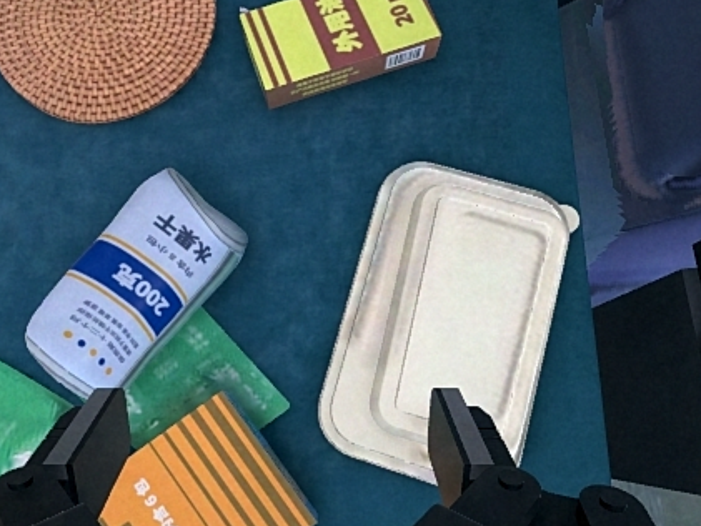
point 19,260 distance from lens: 0.368 meters
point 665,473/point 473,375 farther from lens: point 665,473
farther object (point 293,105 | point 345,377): point 293,105
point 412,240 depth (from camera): 0.358 meters
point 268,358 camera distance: 0.358 meters
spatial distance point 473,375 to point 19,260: 0.290 meters
